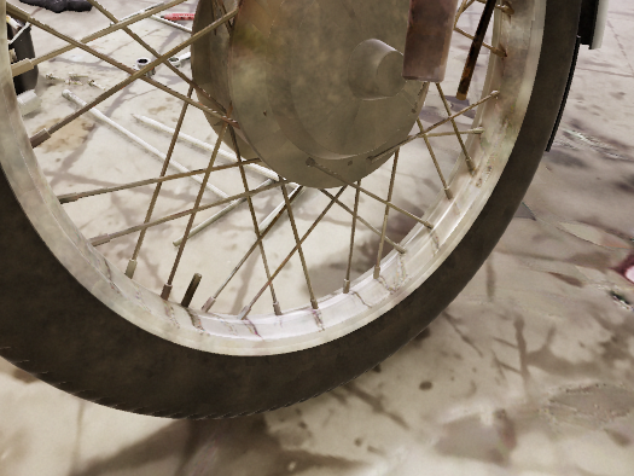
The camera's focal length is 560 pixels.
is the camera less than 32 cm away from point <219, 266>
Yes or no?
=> no
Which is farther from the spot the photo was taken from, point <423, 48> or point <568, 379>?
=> point <568, 379>
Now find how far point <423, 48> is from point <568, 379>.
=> 41.0 cm
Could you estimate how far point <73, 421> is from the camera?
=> 51.5 cm
